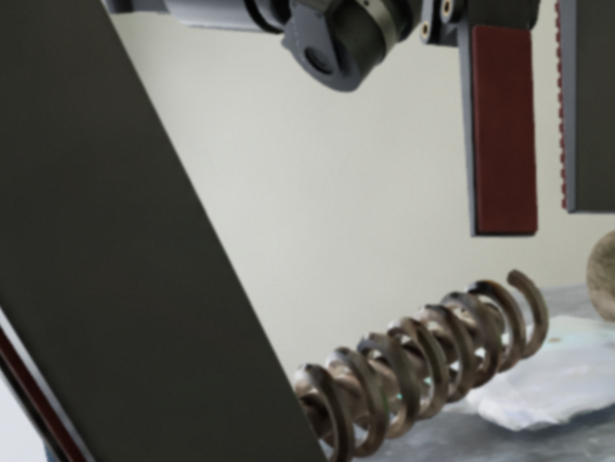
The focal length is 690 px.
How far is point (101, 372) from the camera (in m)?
0.069
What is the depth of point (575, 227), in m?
2.065
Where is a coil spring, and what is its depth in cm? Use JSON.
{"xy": [341, 405], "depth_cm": 9.7}
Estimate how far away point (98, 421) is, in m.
0.069
